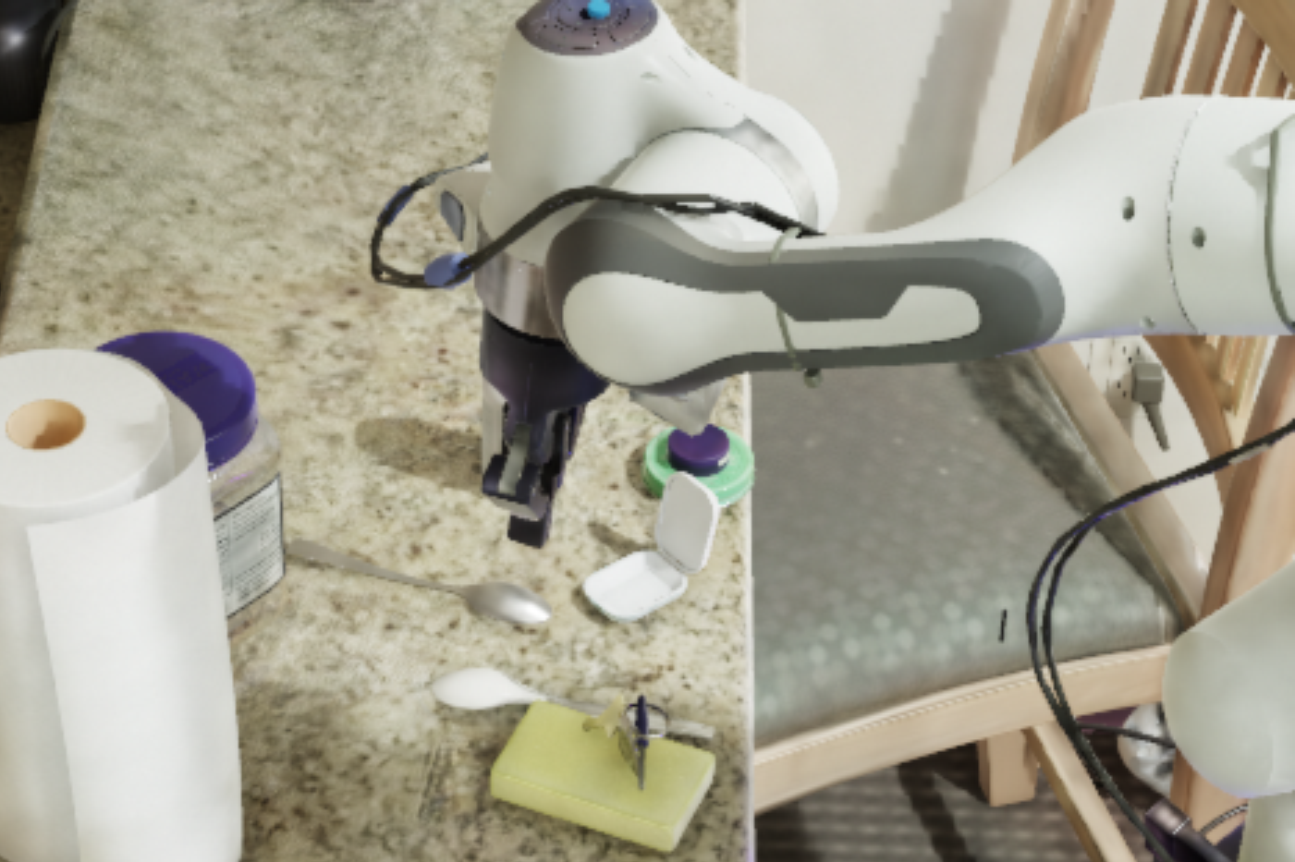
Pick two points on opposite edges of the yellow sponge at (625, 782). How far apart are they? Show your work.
Actual size ≈ 11.7 cm
Endpoints: (506, 745), (698, 805)
Apparent size = √((698 - 506)² + (805 - 745)²) = 201 px
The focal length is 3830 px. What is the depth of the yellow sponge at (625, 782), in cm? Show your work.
Depth = focal length · actual size / apparent size = 3830 · 11.7 / 201 = 222.9 cm
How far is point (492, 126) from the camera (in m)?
1.930
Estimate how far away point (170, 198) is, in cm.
267.0
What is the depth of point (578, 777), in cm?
220.6
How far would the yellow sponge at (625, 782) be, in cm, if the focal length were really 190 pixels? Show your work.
Depth = focal length · actual size / apparent size = 190 · 11.7 / 201 = 11.1 cm
